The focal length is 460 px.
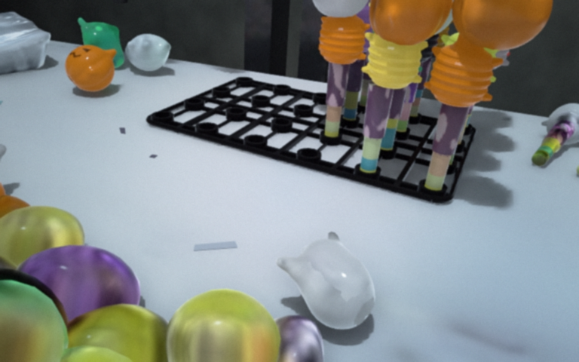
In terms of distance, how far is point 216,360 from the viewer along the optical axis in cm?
12.4

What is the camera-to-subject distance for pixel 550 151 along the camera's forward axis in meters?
0.291

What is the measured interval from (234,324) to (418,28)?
0.148 metres

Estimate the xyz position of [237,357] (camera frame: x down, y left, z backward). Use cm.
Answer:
(4.7, 1.4, -12.4)

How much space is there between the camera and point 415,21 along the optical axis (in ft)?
0.652

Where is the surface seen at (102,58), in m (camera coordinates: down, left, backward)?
(-0.091, 0.139, -0.344)

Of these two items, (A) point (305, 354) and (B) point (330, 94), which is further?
(B) point (330, 94)

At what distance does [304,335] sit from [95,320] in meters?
0.060

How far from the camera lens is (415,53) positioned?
0.218m

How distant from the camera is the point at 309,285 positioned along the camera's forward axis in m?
0.151

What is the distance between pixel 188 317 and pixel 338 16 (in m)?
0.191

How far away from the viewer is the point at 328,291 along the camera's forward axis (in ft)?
0.478

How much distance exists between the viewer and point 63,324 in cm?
11.5

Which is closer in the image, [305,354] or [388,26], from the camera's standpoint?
[305,354]

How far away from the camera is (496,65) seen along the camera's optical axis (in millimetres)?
208

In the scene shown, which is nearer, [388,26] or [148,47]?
[388,26]

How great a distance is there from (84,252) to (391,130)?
190 millimetres
